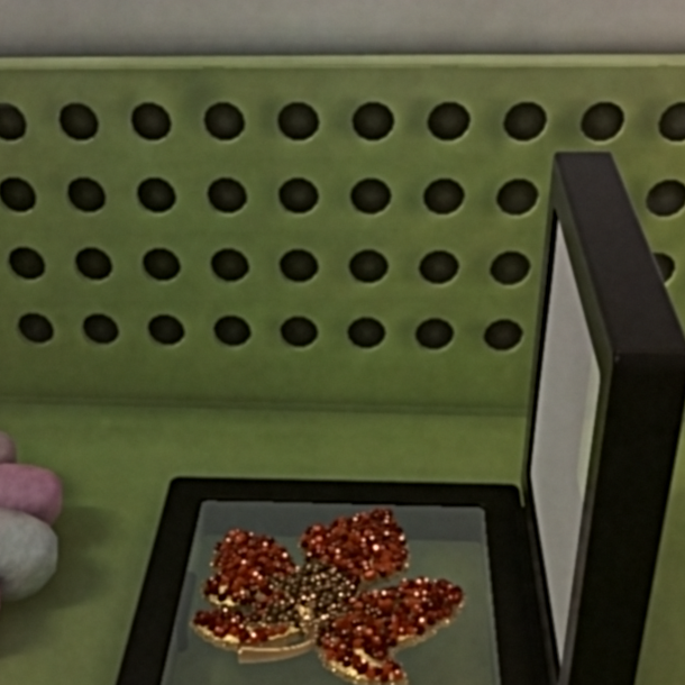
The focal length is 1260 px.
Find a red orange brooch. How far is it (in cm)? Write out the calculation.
Pixel: (326, 583)
Opposite edges: (211, 563), (456, 615)
Apparent span = sqrt((456 - 211)**2 + (615 - 563)**2) = 250 px
Real span ~ 4.4 cm
Distance = focal length * real span / apparent span = 1260 * 4.4 / 250 = 22.2 cm
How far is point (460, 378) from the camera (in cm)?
27.6
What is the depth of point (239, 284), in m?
0.270
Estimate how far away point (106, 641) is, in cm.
22.2
